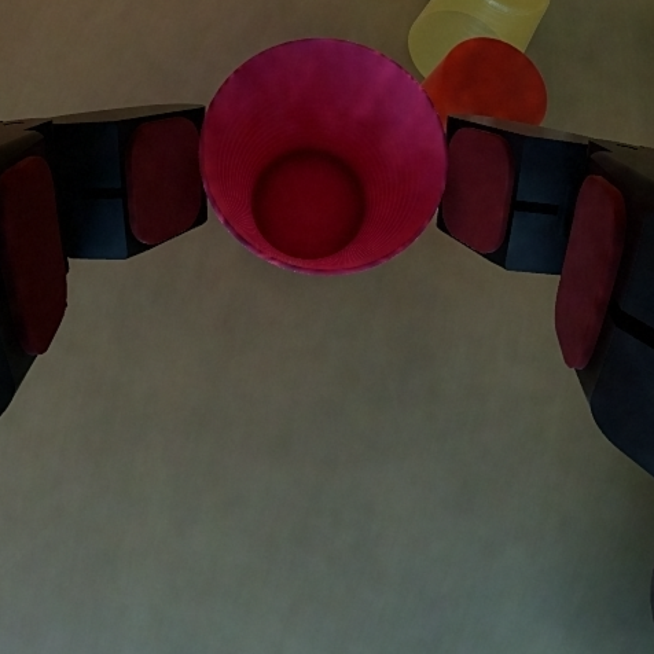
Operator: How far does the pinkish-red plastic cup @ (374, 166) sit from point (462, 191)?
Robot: 2.6 inches
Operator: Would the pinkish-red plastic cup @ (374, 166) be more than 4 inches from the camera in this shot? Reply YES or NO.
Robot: YES
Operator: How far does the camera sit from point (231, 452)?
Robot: 10.1 inches
